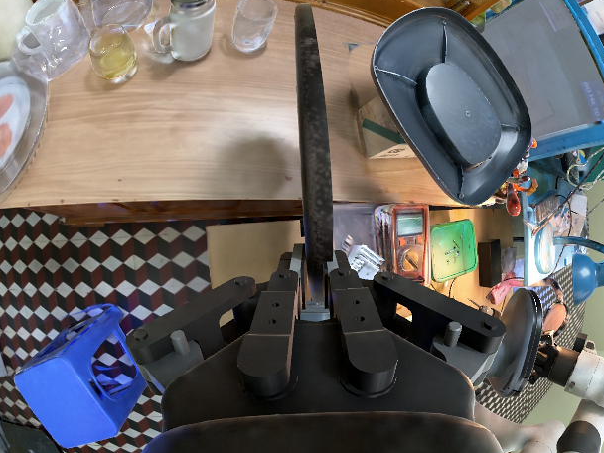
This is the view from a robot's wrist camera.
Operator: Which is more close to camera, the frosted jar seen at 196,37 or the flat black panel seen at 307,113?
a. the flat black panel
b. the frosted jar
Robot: a. the flat black panel
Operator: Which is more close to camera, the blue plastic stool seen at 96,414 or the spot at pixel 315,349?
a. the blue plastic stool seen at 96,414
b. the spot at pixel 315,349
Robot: b. the spot at pixel 315,349
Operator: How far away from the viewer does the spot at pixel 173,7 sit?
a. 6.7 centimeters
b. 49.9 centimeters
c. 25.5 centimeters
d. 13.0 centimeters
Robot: c. 25.5 centimeters
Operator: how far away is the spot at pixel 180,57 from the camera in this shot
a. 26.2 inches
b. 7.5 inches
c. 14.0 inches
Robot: c. 14.0 inches
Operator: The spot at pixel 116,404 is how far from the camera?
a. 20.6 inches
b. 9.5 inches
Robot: a. 20.6 inches
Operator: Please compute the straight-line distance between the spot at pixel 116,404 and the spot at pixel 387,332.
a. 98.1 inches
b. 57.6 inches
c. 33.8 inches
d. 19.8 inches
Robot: c. 33.8 inches
